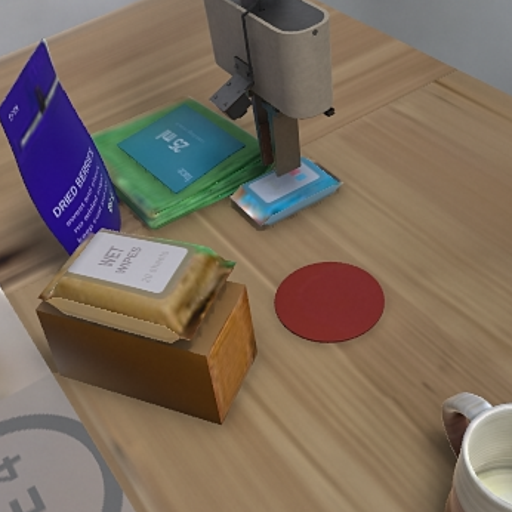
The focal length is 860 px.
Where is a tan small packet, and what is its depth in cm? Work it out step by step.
Position in the image: (107, 277)
Opposite edges: (122, 329), (149, 237)
Size in the image = √((149 - 122)² + (329 - 237)²) = 96 px
Actual size ≈ 7.6 cm
Distance from the camera = focal length × actual size / size in the image = 860 × 7.6 / 96 = 68.1 cm
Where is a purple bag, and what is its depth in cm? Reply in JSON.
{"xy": [48, 151], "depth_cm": 77.1}
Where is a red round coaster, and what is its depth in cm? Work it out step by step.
Position in the image: (344, 289)
Opposite edges: (274, 302), (384, 302)
Size in the image = 384 - 274 = 110 px
Actual size ≈ 9.2 cm
Distance from the camera = focal length × actual size / size in the image = 860 × 9.2 / 110 = 71.9 cm
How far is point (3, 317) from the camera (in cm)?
78.7
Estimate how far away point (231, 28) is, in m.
0.746
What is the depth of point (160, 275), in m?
0.628
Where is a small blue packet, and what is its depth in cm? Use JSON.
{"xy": [280, 197], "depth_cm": 82.2}
